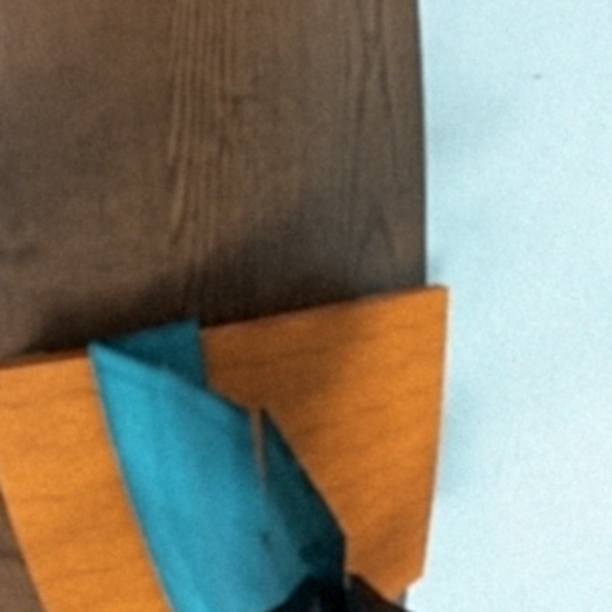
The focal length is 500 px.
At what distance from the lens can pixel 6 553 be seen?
15.35 inches

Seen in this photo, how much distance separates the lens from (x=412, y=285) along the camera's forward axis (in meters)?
0.646

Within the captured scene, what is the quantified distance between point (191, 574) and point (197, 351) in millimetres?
175

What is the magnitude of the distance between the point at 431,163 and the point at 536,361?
0.284m

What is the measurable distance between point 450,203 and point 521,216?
0.103 metres

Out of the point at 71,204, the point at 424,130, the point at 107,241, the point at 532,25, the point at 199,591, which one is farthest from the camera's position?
the point at 424,130

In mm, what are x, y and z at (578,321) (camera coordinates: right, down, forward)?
(298, 24, 495)

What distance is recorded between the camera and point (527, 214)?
0.522m

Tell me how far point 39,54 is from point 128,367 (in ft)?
0.874

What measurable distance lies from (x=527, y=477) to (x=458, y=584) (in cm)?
26.6

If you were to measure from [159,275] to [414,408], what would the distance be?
1.016 ft

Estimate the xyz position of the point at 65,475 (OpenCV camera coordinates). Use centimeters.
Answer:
(-17.5, 12.9, 32.7)

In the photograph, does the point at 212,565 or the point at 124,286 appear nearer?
the point at 212,565

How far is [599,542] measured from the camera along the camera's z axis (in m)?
0.503

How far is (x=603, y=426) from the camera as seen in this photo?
0.487 meters

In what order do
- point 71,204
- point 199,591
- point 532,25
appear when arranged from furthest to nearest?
point 532,25 → point 71,204 → point 199,591

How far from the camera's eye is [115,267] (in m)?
0.415

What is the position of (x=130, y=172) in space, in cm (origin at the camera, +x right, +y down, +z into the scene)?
(-15.3, -11.3, 40.5)

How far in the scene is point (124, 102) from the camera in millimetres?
387

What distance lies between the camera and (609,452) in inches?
19.08

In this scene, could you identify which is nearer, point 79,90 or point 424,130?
point 79,90

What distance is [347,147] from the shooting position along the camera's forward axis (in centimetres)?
54.0

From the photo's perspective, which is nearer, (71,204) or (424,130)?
(71,204)
